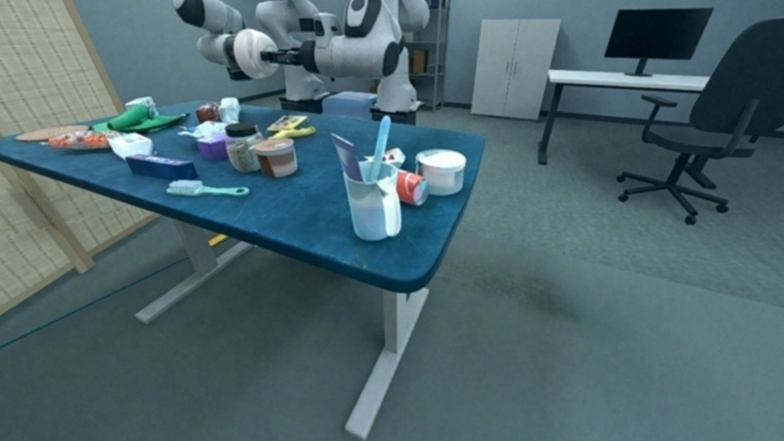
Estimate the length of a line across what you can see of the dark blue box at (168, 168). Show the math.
Physical span ≈ 16.4 cm
Edge pixels: (127, 162), (196, 173)
Span in the image = √((196 − 127)² + (173 − 162)²) = 70 px
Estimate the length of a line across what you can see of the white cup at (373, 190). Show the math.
Physical span ≈ 12.4 cm
Edge pixels: (368, 160), (383, 238)
Span in the image = √((383 − 368)² + (238 − 160)²) = 79 px
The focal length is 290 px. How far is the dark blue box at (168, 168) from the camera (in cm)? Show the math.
Distance from the camera = focal length × physical span / span in the image = 290 × 16.4 / 70 = 67.9 cm
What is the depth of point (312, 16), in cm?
119.8
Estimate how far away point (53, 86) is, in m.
1.244
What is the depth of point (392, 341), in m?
1.002
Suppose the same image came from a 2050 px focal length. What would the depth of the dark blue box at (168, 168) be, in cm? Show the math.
Distance from the camera = focal length × physical span / span in the image = 2050 × 16.4 / 70 = 480.3 cm
